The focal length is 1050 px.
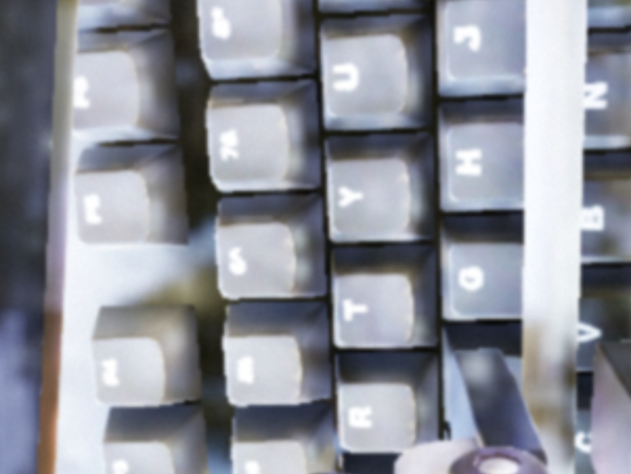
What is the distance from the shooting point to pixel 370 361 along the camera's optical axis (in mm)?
182

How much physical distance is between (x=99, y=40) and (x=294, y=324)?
2.24 inches

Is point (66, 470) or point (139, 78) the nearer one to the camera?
point (139, 78)

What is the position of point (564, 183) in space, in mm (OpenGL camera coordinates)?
(37, 8, -157)

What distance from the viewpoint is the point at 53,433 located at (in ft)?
0.422

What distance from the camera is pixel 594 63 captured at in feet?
0.535

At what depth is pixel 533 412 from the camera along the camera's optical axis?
0.165 metres

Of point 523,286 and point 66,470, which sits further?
point 66,470

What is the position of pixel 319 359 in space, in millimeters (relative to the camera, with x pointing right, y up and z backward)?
(1, -21, -182)

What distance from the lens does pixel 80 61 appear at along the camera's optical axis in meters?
0.171

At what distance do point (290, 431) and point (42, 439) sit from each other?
62 mm

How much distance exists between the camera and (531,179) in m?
0.159

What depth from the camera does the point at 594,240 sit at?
0.168 m

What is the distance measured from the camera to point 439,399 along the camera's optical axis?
0.610ft

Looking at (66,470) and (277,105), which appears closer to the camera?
(277,105)

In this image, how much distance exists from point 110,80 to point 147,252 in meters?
0.033

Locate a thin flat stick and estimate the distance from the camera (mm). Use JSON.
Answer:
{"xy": [550, 300], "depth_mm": 160}

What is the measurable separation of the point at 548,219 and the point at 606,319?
0.077 feet
